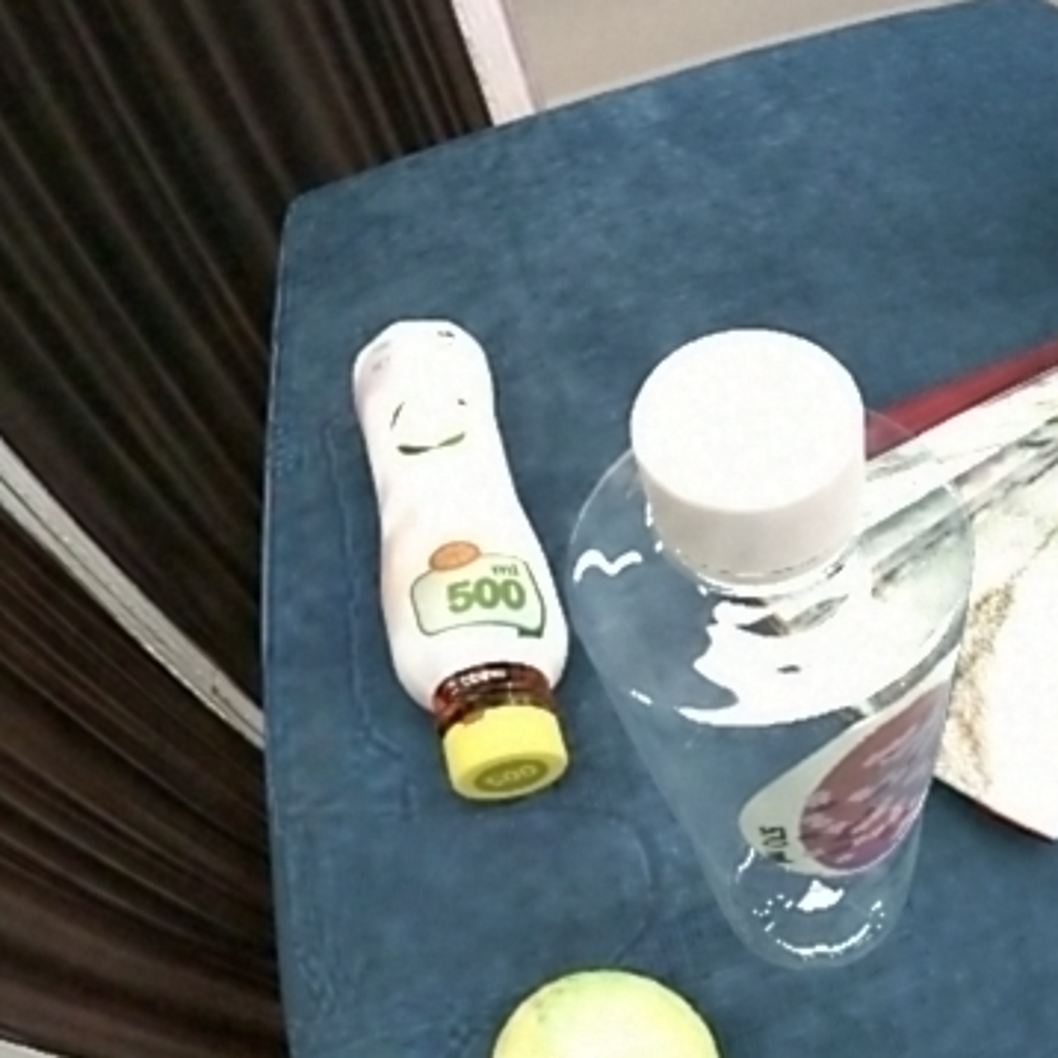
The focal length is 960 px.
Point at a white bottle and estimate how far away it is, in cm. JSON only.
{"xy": [462, 565], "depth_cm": 33.2}
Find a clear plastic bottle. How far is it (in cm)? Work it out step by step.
Pixel: (778, 790)
Edges: (627, 729), (957, 666)
Size in the image = √((957 − 627)² + (729 − 666)²) = 336 px
Real size ≈ 5.1 cm
Depth = focal length × real size ÷ size in the image = 960 × 5.1 ÷ 336 = 14.6 cm
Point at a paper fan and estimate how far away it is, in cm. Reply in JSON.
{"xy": [1053, 447], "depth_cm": 35.7}
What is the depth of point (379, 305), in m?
0.546
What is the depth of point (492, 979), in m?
0.292
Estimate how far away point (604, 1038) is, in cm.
21.7
